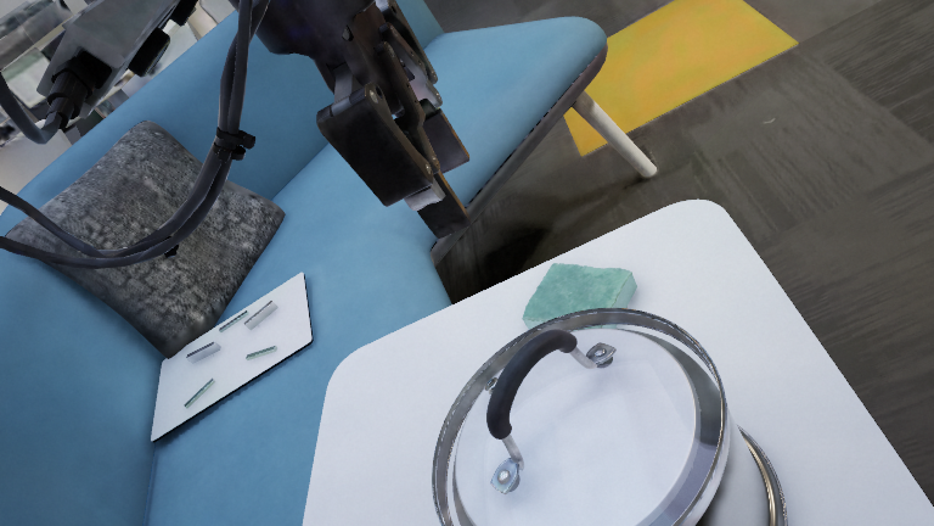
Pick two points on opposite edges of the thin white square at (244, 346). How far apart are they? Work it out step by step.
True span ≈ 30.4 cm
Edges: (155, 404), (308, 306)
Span in the image = √((308 - 155)² + (404 - 306)²) = 182 px
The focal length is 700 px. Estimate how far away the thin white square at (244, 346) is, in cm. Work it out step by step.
Distance = focal length · true span / span in the image = 700 · 30.4 / 182 = 116.9 cm
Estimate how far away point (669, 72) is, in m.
1.992
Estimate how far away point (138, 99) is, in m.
1.456
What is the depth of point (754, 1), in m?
2.026
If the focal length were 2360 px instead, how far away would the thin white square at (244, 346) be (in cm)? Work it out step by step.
Distance = focal length · true span / span in the image = 2360 · 30.4 / 182 = 394.2 cm
